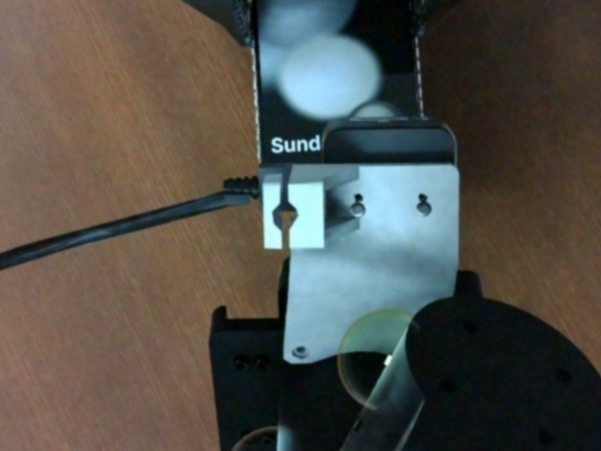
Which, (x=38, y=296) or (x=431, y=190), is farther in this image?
(x=38, y=296)

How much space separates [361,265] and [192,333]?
0.688 feet

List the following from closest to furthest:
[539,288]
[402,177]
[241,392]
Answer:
[402,177], [241,392], [539,288]

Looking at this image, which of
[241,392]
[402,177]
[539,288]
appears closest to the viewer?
[402,177]

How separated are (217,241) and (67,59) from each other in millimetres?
118

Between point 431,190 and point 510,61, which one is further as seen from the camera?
point 510,61

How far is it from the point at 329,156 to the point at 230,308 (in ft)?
0.686

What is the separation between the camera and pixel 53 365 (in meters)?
0.568

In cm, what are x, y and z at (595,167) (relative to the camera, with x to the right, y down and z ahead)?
(14.2, -2.8, 57.4)

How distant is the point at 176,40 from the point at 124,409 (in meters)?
0.181

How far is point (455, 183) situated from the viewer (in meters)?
0.367

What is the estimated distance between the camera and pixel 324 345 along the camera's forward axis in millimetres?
391

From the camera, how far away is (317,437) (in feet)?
1.213

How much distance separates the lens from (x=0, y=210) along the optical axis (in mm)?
580

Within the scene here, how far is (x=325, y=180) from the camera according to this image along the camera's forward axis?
351 mm

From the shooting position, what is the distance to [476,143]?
577mm

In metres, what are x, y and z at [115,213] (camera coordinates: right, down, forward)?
(-0.089, -0.006, 0.578)

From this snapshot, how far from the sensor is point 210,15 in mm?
472

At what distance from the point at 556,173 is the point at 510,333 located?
0.914 ft

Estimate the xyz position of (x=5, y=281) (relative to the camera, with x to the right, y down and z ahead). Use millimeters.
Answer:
(-141, 27, 575)

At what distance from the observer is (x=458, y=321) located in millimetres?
306

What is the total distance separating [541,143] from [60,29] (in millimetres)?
243
